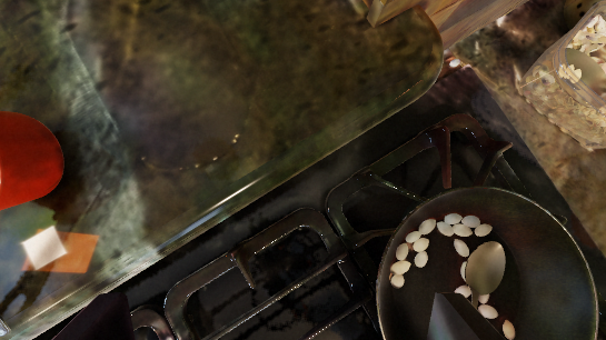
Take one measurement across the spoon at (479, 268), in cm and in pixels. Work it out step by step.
True size: about 4.0 cm
Opposite edges: (468, 257), (498, 286)
Apparent size = sqrt((498 - 468)^2 + (286 - 257)^2) = 42 px
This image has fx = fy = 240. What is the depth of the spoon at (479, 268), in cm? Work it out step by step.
Depth = focal length * true size / apparent size = 240 * 4.0 / 42 = 22.9 cm
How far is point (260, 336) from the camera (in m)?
0.295
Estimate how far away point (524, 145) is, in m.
0.336
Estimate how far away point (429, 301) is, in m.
0.250
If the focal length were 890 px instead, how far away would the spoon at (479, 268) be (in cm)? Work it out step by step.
Depth = focal length * true size / apparent size = 890 * 4.0 / 42 = 84.8 cm
